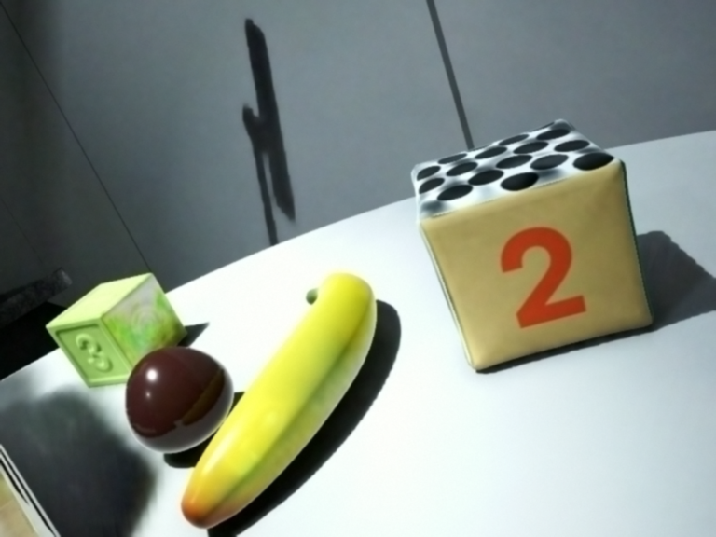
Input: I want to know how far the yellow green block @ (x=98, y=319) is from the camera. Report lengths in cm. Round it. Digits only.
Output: 35
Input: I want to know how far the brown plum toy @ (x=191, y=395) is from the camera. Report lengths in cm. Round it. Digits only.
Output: 26
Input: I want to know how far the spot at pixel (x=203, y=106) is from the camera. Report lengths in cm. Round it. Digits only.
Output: 127
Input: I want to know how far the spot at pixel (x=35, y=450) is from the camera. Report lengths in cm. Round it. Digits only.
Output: 34
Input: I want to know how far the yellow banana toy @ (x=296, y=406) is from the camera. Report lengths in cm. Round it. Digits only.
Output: 23
